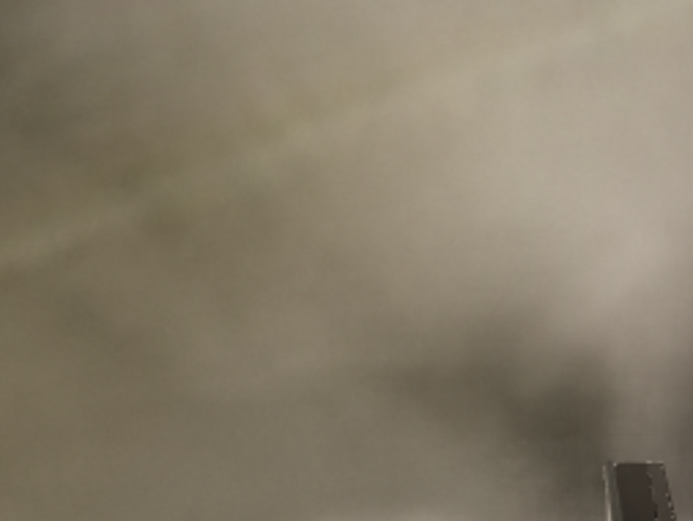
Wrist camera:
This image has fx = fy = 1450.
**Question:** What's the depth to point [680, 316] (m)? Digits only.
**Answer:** 0.175

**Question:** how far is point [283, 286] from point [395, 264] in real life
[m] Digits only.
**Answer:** 0.014

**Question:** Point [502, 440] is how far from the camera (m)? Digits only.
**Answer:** 0.183

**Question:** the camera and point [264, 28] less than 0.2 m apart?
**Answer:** yep

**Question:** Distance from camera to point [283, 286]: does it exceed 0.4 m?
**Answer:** nope

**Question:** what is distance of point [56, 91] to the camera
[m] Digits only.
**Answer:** 0.178

